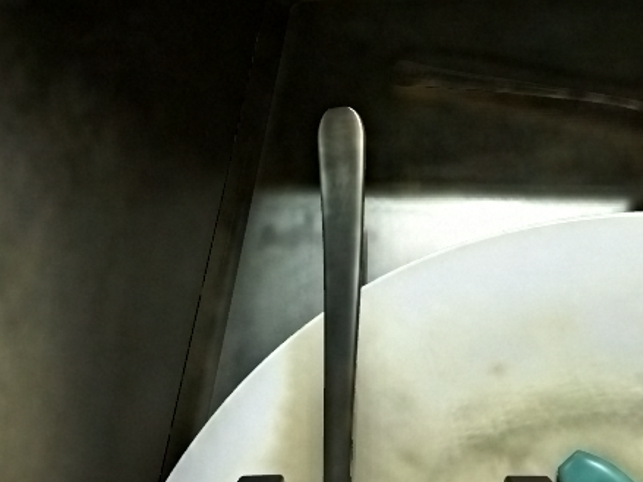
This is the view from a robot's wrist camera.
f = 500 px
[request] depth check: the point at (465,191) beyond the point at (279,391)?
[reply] yes
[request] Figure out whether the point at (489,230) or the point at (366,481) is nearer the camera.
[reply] The point at (366,481) is closer.
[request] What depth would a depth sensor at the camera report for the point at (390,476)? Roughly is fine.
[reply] Approximately 13 centimeters.
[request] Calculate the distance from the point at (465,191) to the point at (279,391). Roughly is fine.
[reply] Estimated: 9 centimeters.
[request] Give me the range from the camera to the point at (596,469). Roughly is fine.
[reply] Depth: 11 centimeters.
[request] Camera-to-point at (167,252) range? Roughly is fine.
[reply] About 16 centimeters from the camera.
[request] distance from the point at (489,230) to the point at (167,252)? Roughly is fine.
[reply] It comes to 10 centimeters.
